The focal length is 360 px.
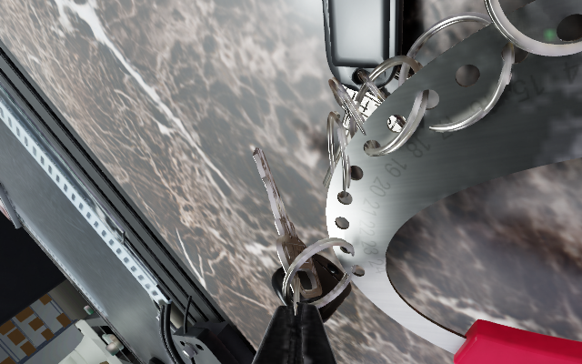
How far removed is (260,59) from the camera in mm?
120

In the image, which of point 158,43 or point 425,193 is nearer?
point 425,193

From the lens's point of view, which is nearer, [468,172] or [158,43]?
[468,172]

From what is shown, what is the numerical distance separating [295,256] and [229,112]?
68 mm

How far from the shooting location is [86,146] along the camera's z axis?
0.26m

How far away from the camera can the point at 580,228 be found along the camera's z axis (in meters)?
0.09

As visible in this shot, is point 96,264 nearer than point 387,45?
No

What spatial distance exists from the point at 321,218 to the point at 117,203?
0.665 ft

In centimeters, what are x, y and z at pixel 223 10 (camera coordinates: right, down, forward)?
(-2.2, -5.6, 11.8)

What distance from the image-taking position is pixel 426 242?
11.9 centimetres

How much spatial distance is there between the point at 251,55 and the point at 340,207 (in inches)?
2.48

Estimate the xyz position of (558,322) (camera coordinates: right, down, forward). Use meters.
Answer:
(0.079, 0.042, 0.106)

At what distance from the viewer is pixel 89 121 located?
0.23 metres

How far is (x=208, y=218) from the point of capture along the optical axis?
0.20 m

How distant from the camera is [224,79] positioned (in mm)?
135

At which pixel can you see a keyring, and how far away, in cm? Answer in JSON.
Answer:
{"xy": [526, 130], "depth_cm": 6.5}

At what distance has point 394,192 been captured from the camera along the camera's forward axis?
8.3cm

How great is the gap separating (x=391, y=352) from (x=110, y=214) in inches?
9.87
